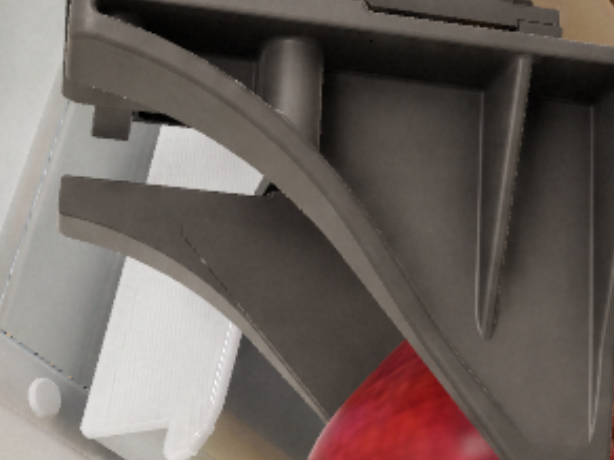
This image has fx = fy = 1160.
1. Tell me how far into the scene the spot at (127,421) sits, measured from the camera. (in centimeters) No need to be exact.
35
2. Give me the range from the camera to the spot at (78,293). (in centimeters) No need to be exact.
39
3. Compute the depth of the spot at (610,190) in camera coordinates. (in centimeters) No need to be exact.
21
